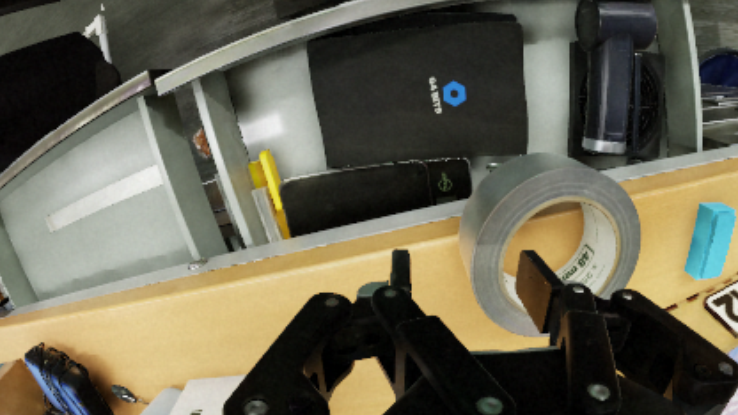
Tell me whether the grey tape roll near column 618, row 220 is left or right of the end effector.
right
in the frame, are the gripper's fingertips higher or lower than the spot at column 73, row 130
Lower.
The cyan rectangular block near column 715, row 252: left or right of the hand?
right
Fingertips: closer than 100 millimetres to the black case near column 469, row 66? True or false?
False.
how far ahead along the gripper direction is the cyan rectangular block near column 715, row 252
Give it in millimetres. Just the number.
55
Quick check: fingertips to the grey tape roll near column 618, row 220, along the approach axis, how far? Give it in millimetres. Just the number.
32
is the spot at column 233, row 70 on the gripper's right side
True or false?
False.
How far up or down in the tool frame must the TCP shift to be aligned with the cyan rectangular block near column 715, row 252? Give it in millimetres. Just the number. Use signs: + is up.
-25
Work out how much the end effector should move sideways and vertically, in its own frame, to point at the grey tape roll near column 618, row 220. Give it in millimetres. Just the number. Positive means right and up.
(102, 11)
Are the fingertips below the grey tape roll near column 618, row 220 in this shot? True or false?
True.
